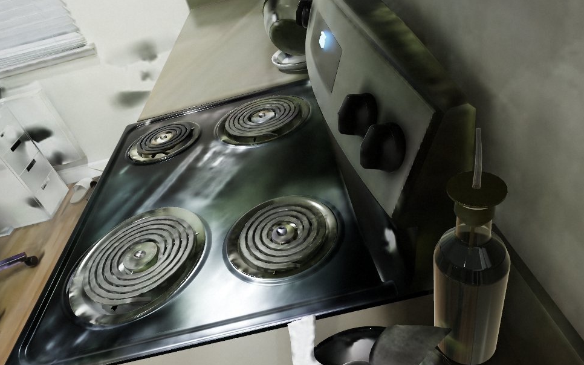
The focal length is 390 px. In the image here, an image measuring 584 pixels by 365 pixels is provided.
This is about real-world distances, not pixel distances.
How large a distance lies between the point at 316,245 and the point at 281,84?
25.63 inches

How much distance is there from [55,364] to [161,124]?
0.693m

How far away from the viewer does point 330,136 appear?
0.828 m

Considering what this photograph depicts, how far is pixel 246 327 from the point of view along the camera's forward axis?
50.6 cm

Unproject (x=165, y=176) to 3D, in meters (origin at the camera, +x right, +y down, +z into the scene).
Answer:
(-0.279, -0.014, 0.864)

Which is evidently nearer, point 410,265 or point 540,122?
point 540,122

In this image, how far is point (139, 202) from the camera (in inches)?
31.64

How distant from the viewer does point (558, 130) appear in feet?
0.908

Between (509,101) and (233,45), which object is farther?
(233,45)

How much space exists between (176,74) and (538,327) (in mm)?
1327

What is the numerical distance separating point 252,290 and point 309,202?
0.191 meters

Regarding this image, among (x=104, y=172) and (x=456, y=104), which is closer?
(x=456, y=104)

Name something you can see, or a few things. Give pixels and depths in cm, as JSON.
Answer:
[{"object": "range knob", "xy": [363, 111], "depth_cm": 45.1}, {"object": "bottle", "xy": [474, 292], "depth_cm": 33.5}]

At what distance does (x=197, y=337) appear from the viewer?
1.675ft

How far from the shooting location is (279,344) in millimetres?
480

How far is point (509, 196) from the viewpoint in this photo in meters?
0.371

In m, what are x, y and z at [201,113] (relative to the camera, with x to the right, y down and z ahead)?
(-0.252, -0.192, 1.086)

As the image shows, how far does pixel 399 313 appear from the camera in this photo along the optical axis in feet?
1.562
